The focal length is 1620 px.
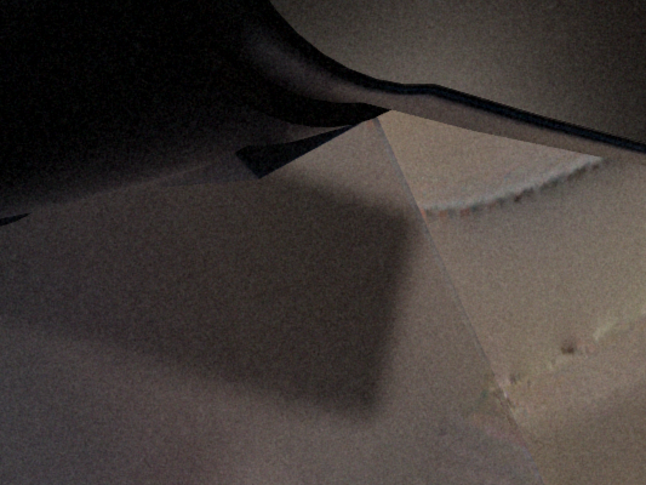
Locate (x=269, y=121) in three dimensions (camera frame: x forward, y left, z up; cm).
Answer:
(18.5, 0.6, 1.4)

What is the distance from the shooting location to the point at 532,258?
0.45 m

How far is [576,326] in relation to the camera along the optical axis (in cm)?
45.2

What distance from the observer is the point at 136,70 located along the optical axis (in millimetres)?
192

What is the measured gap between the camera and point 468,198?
43.1cm

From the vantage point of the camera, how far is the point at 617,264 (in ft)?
1.53

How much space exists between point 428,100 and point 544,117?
0.47 inches

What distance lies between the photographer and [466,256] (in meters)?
0.42

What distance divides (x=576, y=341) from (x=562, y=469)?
39 mm

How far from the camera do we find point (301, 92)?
178 mm

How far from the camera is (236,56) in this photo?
0.18 metres

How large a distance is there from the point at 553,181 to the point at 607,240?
25mm

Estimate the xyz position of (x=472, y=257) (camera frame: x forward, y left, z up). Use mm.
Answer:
(424, -38, -4)

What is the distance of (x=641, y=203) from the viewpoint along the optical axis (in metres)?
0.47

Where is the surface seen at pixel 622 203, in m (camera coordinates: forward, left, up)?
(0.469, -0.085, 0.011)
